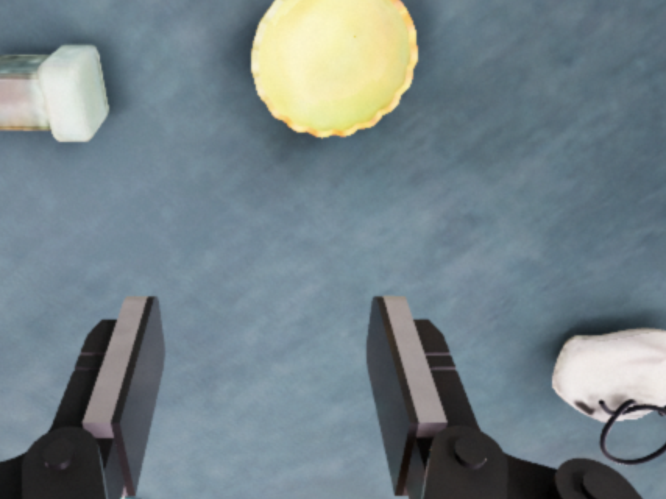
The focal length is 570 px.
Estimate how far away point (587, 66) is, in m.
0.177
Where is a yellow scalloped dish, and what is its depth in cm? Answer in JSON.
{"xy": [365, 35], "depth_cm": 16.8}
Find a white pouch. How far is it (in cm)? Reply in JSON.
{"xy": [623, 382], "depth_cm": 22.9}
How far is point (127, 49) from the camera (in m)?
0.176
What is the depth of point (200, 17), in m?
0.170
